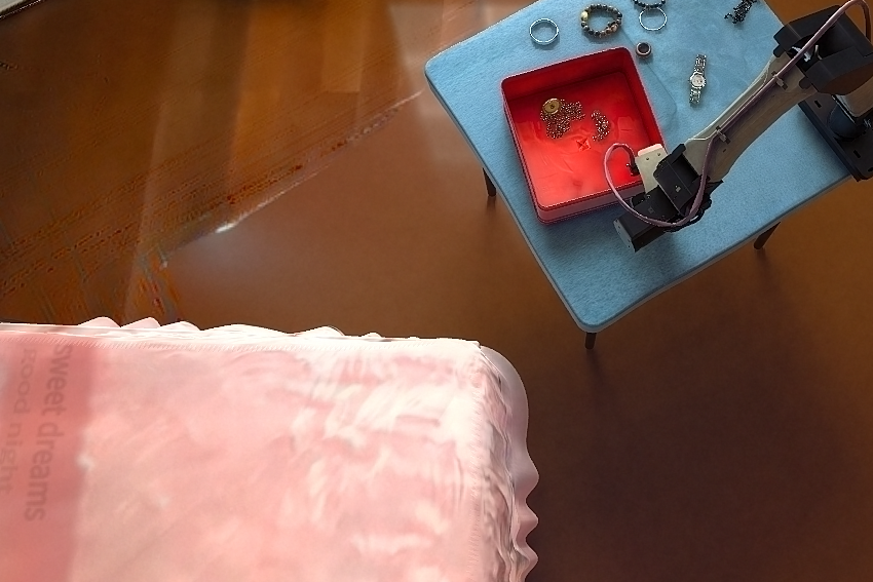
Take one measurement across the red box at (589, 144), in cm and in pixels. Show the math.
Physical size: about 26.9 cm
Opposite edges: (563, 60), (609, 206)
Size in the image = sqrt((609 - 563)^2 + (206 - 60)^2) = 153 px
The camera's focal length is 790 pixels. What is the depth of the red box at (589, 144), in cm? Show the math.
Distance = focal length * physical size / size in the image = 790 * 26.9 / 153 = 138.9 cm
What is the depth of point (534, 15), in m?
1.459
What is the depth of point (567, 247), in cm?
134.9
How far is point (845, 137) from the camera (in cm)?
131.3
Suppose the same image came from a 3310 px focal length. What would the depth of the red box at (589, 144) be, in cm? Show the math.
Distance = focal length * physical size / size in the image = 3310 * 26.9 / 153 = 582.0 cm
